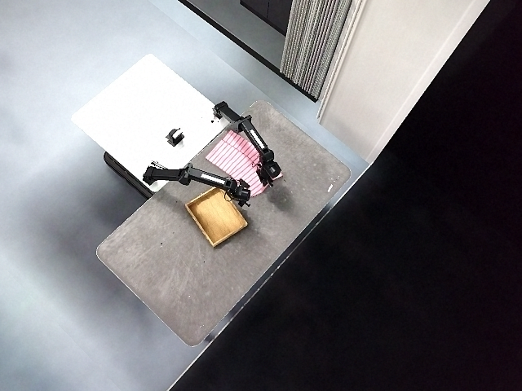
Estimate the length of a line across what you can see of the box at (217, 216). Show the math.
Physical span ≈ 30.3 cm
Edge pixels: (201, 193), (230, 236)
Span in the image = sqrt((230 - 201)^2 + (236 - 193)^2) = 52 px
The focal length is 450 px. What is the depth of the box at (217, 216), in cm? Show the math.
Distance = focal length * physical span / span in the image = 450 * 30.3 / 52 = 262.2 cm
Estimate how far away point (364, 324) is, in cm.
317.5
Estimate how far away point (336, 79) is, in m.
3.152
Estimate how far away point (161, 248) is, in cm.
250.2
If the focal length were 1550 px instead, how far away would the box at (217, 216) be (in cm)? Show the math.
Distance = focal length * physical span / span in the image = 1550 * 30.3 / 52 = 903.2 cm
